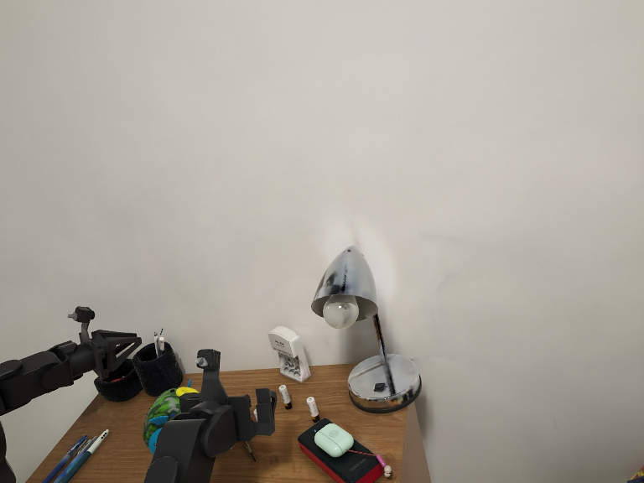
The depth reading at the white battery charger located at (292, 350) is 110.3 cm.
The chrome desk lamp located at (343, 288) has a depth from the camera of 85.5 cm.
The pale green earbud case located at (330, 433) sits 90.3 cm from the camera.
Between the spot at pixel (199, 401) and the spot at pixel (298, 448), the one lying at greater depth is the spot at pixel (298, 448).
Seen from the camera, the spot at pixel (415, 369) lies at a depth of 103.8 cm.
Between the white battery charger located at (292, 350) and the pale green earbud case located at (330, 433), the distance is 23.2 cm.
